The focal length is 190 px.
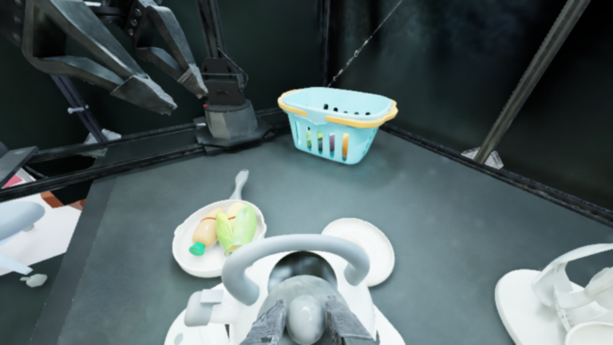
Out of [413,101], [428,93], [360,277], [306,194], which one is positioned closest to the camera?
[360,277]

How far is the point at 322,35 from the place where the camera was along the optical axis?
0.721 m

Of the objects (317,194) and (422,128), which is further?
(422,128)

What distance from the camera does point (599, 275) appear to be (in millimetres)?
201

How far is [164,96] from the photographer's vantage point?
155 millimetres

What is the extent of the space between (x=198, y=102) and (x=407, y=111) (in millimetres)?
664

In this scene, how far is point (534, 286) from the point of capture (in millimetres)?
201

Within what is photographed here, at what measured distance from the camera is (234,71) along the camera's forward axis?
1.527 feet

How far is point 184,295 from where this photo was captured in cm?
23.1

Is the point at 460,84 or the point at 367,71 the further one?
the point at 367,71

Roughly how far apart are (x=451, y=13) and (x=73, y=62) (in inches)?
24.16

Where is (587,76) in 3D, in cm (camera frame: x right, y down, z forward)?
(44.5, -15.2, 30.5)

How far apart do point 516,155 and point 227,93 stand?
66.6 cm

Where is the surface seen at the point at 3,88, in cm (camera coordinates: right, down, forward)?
(-68.6, -19.1, 43.7)

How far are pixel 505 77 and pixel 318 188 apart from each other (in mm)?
429

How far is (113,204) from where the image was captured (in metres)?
0.352

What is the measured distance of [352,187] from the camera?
0.396 m
